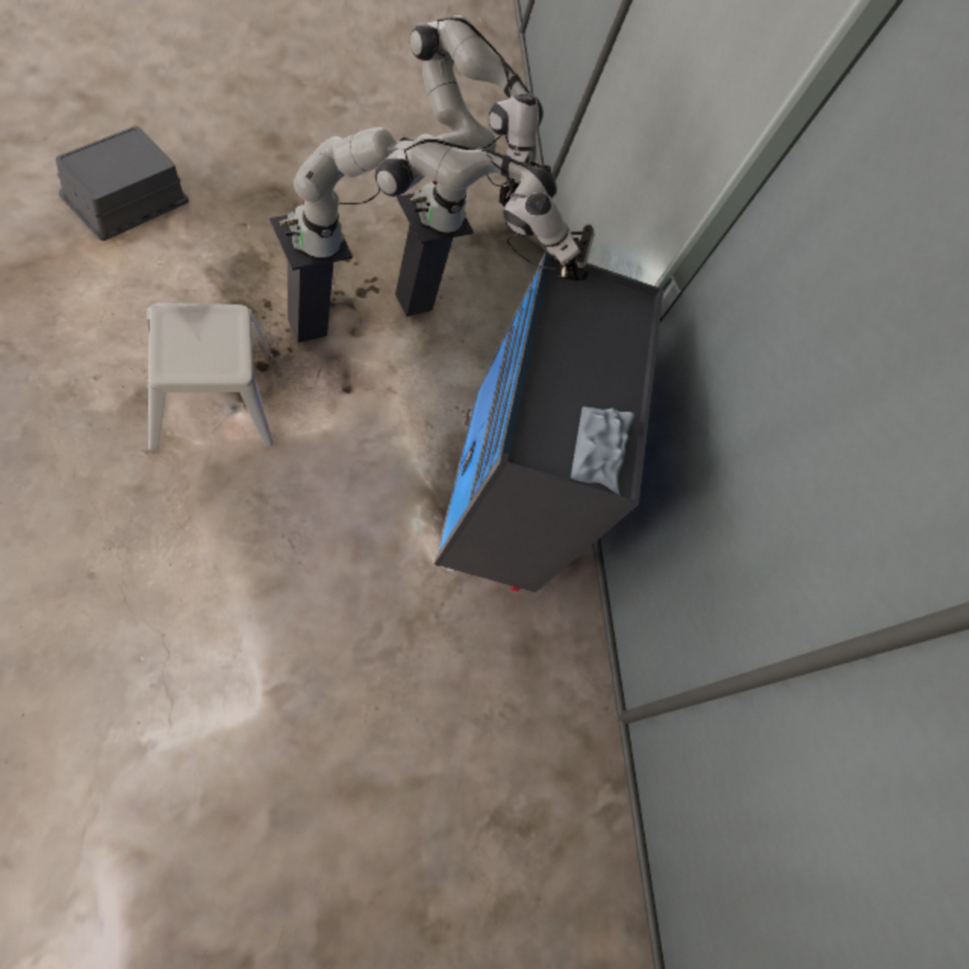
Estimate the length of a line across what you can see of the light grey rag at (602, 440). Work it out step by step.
Actual size ≈ 22.0 cm
Opposite edges: (596, 482), (608, 409)
Size in the image = √((608 − 596)² + (482 − 409)²) = 74 px
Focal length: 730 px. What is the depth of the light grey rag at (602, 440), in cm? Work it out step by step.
Depth = focal length × actual size / size in the image = 730 × 22.0 / 74 = 217.0 cm
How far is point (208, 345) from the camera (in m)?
2.53
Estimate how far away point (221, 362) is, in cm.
251.6
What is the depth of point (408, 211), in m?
2.81
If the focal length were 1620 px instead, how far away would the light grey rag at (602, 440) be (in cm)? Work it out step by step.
Depth = focal length × actual size / size in the image = 1620 × 22.0 / 74 = 481.6 cm
